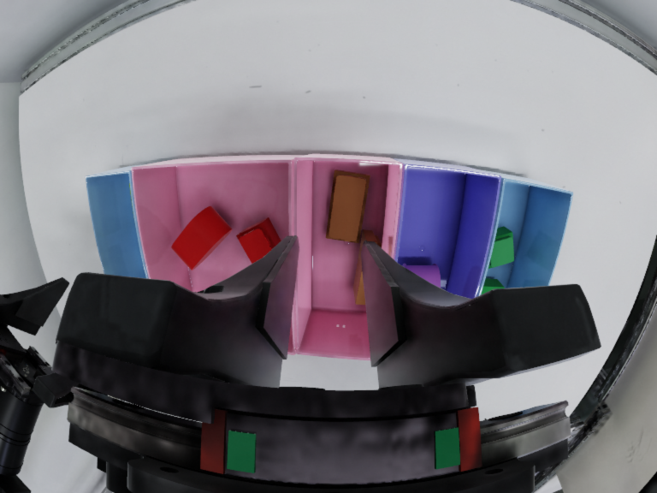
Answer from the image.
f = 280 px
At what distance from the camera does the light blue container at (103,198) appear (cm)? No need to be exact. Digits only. 24
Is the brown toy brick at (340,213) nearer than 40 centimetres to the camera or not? yes
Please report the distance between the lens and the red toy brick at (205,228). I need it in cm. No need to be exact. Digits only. 24
